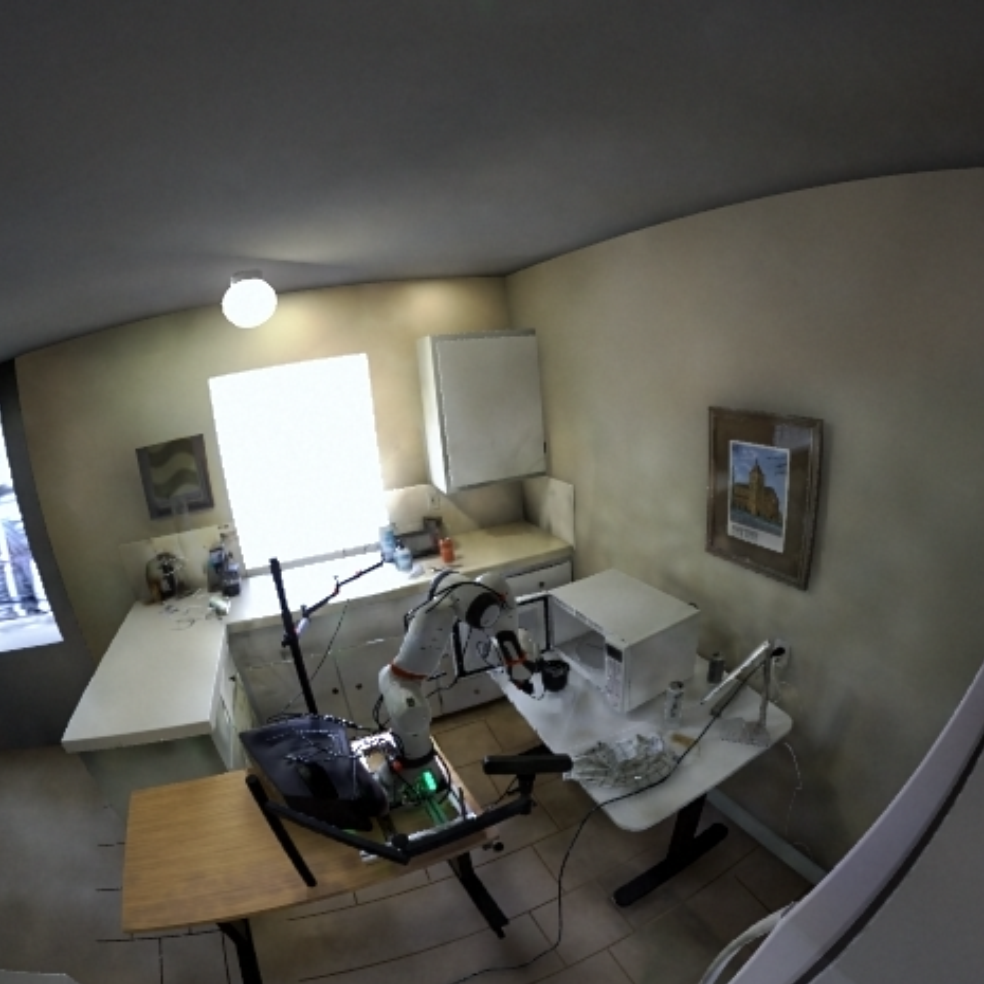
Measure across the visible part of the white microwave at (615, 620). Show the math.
Real span ≈ 44.6 cm
Edges: (577, 671), (644, 584)
Span in pixels = sqrt((644 - 577)^2 + (671 - 584)^2) = 110 px
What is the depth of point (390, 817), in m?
1.234
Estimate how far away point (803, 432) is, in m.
1.296
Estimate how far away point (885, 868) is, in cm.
28.2
